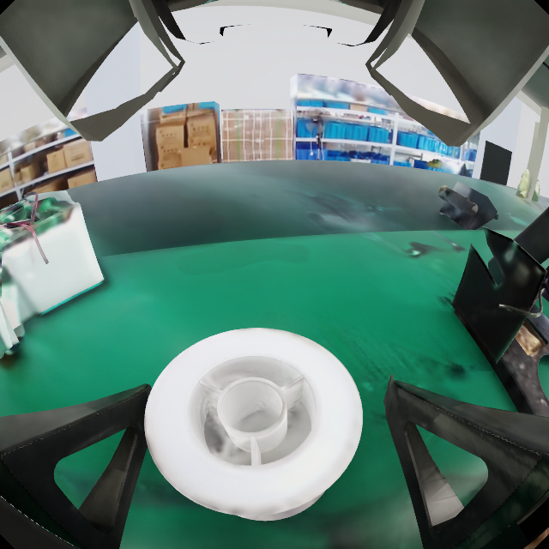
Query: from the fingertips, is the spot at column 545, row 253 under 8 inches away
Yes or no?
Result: no
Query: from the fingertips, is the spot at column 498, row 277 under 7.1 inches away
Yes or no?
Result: no
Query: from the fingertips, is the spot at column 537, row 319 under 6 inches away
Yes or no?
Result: no
